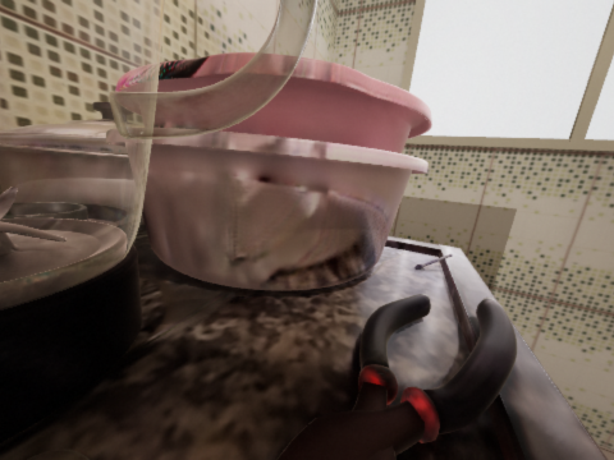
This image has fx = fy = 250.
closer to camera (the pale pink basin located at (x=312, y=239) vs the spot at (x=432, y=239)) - The pale pink basin located at (x=312, y=239).
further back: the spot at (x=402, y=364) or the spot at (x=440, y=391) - The spot at (x=402, y=364).
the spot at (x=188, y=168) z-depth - 11.6 cm.
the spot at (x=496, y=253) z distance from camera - 111.2 cm.
